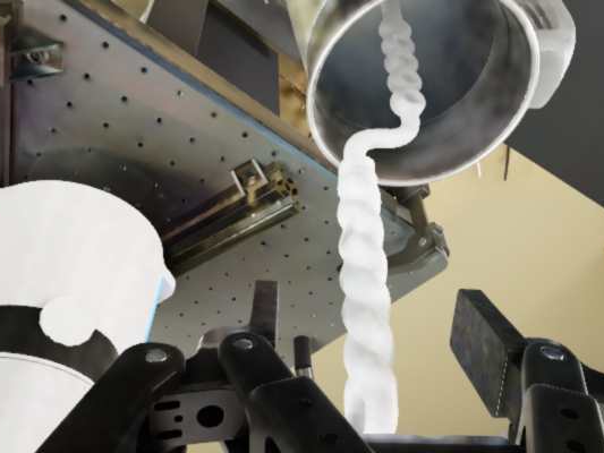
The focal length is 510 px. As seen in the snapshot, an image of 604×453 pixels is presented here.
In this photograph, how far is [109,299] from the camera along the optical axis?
358 mm

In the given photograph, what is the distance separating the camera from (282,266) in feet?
1.767

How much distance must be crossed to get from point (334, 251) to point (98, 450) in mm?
449

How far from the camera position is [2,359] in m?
0.291

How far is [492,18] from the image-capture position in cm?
21.5

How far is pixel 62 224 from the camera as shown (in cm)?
36.1

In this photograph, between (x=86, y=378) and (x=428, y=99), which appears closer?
(x=428, y=99)

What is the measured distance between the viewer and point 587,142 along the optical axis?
0.497 metres

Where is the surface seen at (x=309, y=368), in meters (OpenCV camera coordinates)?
(0.009, 0.167, 0.604)

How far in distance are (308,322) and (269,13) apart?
67.6 cm

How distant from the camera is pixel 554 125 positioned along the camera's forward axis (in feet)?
1.578

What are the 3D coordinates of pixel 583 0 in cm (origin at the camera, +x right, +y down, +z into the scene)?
(21.6, -17.4, 40.0)

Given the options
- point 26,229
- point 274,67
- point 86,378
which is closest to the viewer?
point 86,378

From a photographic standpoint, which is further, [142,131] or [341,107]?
[142,131]

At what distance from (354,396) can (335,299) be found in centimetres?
42.7

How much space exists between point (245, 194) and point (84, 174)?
0.141 meters

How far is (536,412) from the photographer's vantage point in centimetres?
9.3
